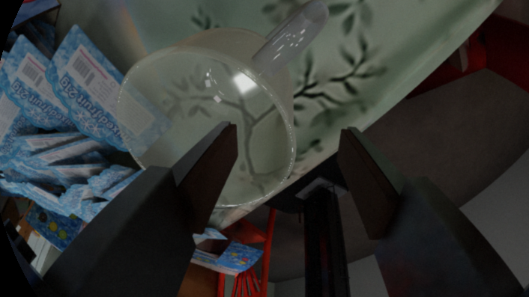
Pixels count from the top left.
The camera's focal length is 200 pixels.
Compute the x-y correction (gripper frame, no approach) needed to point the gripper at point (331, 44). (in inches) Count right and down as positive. (1.3, -1.8)
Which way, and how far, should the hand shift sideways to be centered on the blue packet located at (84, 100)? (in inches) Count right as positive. -7.6
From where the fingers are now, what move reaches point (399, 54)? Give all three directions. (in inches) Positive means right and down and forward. (3.6, -1.7, 3.1)
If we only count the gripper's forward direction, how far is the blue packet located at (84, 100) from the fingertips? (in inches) 1.8
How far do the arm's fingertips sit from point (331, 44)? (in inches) 3.8
